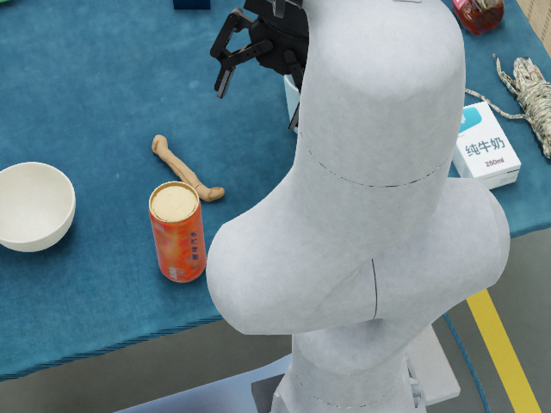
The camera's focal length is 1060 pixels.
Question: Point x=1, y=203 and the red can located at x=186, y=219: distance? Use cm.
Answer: Approximately 28.1 cm.

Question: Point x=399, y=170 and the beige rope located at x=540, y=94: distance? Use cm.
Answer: Approximately 76.4 cm.

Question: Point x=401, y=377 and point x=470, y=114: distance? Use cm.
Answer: Approximately 44.7 cm.

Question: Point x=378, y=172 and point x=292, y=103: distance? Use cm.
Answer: Approximately 67.5 cm.

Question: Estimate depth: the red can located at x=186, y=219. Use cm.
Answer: Approximately 118.0 cm.

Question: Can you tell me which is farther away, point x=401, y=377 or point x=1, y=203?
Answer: Point x=1, y=203.

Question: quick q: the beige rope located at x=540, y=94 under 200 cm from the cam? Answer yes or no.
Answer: Yes.

